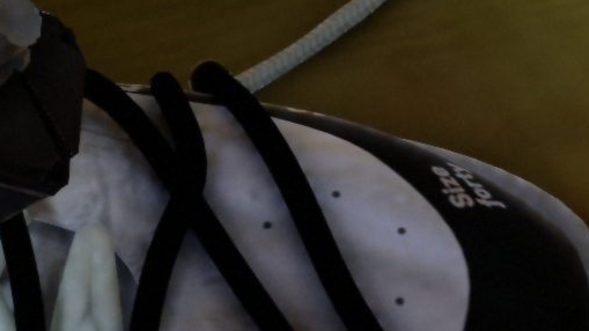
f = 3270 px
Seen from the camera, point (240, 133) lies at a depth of 541 millimetres.
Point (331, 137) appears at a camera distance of 542 millimetres.
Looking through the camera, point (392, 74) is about 607 millimetres away.
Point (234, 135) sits 541 millimetres from the camera.
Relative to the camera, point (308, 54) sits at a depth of 608 millimetres.
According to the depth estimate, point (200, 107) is 546 millimetres from the camera.
